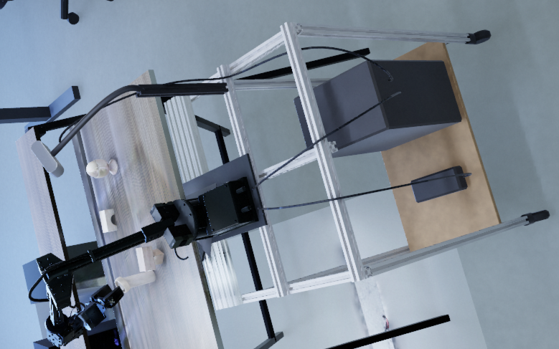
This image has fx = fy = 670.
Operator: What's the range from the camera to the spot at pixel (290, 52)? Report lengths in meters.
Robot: 1.27 m
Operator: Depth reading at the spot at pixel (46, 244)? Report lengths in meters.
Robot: 1.85 m
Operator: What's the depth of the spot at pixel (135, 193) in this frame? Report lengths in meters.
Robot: 1.72 m
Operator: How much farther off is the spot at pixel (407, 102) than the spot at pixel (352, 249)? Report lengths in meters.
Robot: 0.29 m
